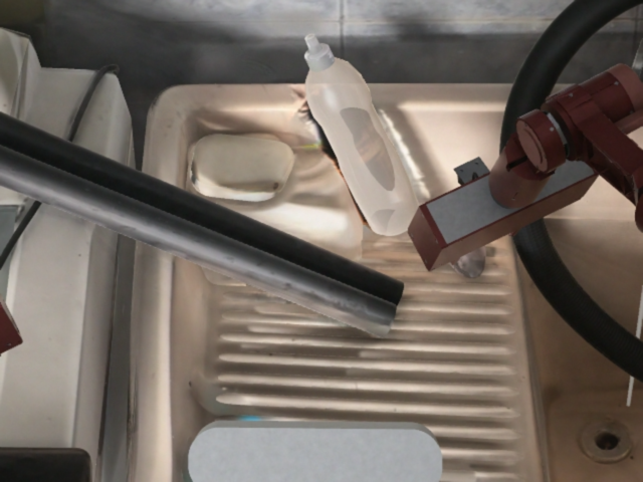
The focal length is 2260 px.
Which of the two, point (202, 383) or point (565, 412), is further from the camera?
point (565, 412)

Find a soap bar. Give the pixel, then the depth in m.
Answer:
(254, 170), 2.157 m

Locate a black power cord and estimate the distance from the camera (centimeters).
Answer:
[114,66], 218.9 centimeters

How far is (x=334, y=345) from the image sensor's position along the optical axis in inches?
83.19

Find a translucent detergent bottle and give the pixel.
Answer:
(392, 203)

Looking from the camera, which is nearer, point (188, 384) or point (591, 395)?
point (188, 384)

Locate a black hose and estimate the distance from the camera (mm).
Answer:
[541, 245], 2211 mm

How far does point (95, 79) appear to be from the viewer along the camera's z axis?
7.089 feet

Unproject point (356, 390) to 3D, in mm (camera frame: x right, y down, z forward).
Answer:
(32, 137, 2075)

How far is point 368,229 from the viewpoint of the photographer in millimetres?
2226

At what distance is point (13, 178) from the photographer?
2025 mm

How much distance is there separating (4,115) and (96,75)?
0.146m

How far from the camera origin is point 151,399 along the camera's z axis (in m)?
2.012

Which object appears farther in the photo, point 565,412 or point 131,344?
point 565,412

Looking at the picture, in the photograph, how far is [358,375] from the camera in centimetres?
208.8

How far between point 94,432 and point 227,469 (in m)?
0.635

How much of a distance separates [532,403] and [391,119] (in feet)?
1.029

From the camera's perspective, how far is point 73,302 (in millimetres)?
2007

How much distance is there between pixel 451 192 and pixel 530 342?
367 millimetres

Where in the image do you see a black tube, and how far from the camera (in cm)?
(59, 197), 203.4 cm

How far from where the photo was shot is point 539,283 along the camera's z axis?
2241 mm

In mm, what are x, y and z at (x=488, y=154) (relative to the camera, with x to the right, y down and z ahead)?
(163, -85, 2206)
